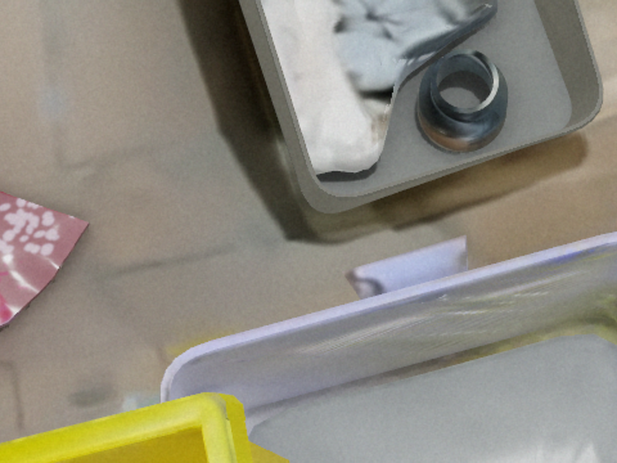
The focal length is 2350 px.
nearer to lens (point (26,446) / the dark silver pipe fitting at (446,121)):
point (26,446)
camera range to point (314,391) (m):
1.19
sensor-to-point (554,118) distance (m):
1.24
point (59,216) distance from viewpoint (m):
1.22
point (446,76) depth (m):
1.24
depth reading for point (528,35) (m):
1.25
